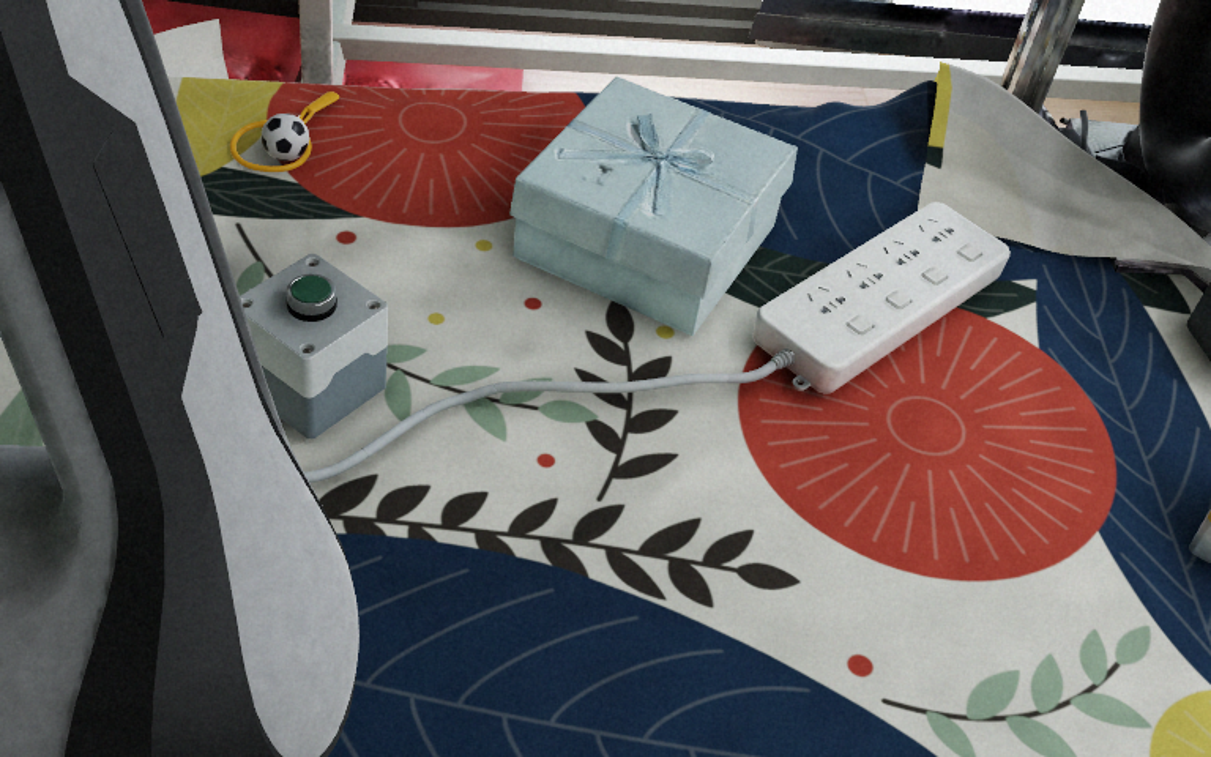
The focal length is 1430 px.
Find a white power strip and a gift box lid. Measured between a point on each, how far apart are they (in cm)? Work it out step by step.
White power strip: at (894, 300), depth ≈ 98.4 cm
Gift box lid: at (672, 156), depth ≈ 99.7 cm
Offset in the image plane ≈ 18.2 cm
Depth offset = 99.7 − 98.4 = 1.3 cm
Total distance = √(offset in the image plane² + depth offset²) = √(18.2² + 1.3²) = 18.2 cm
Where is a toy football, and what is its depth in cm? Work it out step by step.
Location: (290, 134)
Opposite edges: (280, 113), (301, 164)
Size in pixels = √((301 − 280)² + (164 − 113)²) = 55 px
True size ≈ 4.0 cm
Distance from the camera = focal length × true size / size in pixels = 1430 × 4.0 / 55 = 104.0 cm
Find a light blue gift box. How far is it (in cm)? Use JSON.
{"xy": [670, 305], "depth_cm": 97.2}
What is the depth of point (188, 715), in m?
0.320
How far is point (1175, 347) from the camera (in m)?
1.030
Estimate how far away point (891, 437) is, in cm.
93.7
